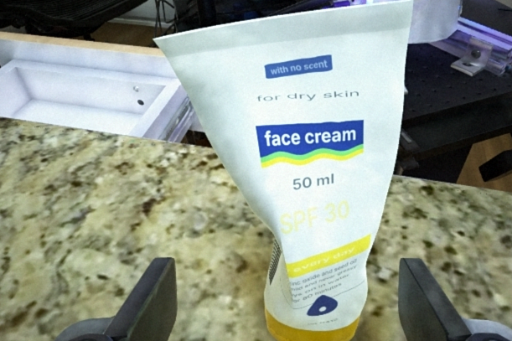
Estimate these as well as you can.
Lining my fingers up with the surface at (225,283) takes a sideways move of 3.2 cm left.
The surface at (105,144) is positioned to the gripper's left.
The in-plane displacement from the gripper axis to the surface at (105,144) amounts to 13.3 cm left and 1.3 cm up.
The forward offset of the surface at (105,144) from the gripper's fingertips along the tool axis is 15.4 cm.
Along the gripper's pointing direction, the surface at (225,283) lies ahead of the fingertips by 6.3 cm.
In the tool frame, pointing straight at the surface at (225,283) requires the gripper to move down.
